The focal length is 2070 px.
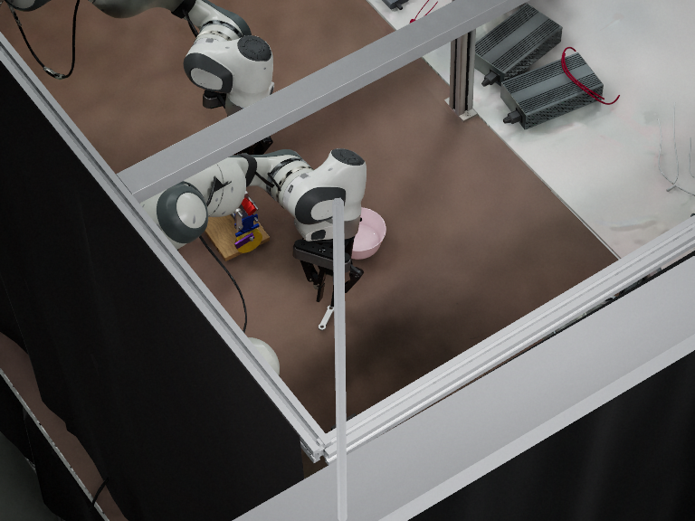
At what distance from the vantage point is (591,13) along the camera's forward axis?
4916 mm

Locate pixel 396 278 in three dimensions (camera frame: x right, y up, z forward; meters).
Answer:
(0.106, -0.038, 4.444)

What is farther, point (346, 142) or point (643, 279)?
point (346, 142)

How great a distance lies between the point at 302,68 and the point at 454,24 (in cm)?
160.3

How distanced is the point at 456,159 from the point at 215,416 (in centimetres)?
166.2

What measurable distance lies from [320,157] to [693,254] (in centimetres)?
178.8

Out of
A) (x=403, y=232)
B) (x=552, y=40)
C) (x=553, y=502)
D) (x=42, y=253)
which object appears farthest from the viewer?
(x=552, y=40)

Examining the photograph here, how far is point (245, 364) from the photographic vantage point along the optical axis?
2.842m

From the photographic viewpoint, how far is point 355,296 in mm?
4416

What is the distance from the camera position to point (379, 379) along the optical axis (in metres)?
4.287

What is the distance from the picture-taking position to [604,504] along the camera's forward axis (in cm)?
345.2

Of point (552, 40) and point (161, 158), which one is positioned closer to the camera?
point (161, 158)

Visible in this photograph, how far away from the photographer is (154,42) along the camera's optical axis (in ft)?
15.958

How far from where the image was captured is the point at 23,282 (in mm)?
3825

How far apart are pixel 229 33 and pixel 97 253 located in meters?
1.084

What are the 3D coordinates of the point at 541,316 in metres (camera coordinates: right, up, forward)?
(0.272, -0.078, 2.899)

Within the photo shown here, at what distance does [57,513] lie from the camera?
177.34 inches

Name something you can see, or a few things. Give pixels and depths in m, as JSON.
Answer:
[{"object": "power supply", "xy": [529, 108], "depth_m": 4.669}]
